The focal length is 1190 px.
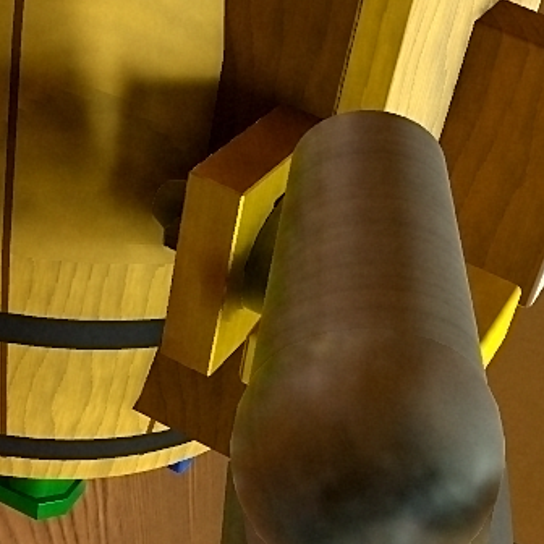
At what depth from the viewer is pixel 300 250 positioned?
0.070 m

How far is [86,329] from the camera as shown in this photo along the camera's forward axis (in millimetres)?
195

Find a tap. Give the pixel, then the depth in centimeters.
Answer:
(357, 358), 6.1 centimeters

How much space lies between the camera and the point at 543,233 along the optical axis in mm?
197

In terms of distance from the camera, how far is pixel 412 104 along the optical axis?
0.173 metres

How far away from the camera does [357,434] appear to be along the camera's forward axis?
59 mm

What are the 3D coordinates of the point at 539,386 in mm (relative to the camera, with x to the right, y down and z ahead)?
(192, 82, 838)

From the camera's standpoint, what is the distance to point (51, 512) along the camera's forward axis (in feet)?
0.971

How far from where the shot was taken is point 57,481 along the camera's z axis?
0.293 meters

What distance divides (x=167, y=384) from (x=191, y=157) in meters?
0.046

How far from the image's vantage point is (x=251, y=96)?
171 mm

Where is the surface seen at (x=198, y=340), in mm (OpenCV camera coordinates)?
(-10, 9, 162)
